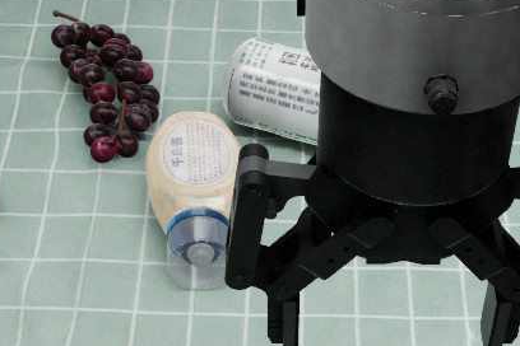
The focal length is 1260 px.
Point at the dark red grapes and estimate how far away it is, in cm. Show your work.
Location: (120, 54)
Edge pixels: (82, 87), (150, 65)
Size in pixels = sqrt((150 - 82)^2 + (87 - 65)^2) = 71 px
Physical size ≈ 5.7 cm
Depth = focal length * physical size / size in pixels = 1260 * 5.7 / 71 = 101.2 cm
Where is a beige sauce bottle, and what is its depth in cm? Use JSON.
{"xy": [198, 181], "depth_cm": 90.7}
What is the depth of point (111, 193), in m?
0.956
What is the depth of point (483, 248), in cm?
51.1
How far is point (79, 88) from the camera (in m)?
1.036
